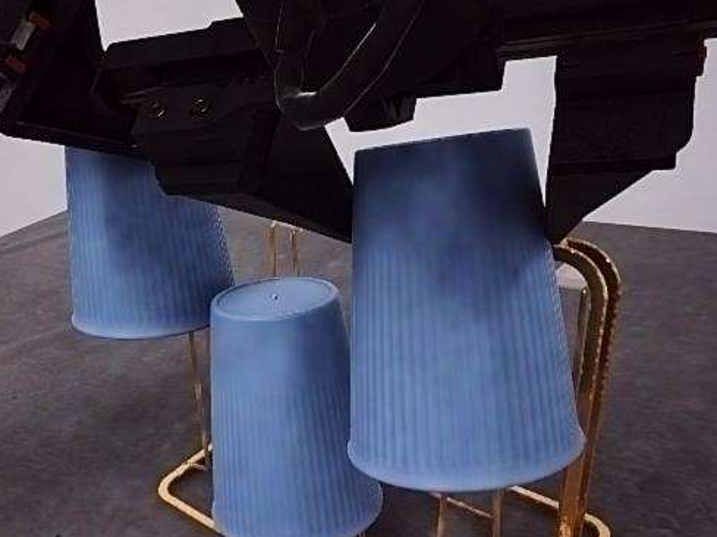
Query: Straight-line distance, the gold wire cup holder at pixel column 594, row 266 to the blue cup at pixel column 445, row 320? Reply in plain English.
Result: Roughly 7.5 cm.
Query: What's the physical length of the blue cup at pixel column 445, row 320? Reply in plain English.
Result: About 10.8 cm, I think.
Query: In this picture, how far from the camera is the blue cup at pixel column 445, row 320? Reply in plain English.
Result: 23.0 cm, roughly.
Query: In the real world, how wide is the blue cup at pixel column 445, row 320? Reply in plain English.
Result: About 6.8 cm, judging by the image.
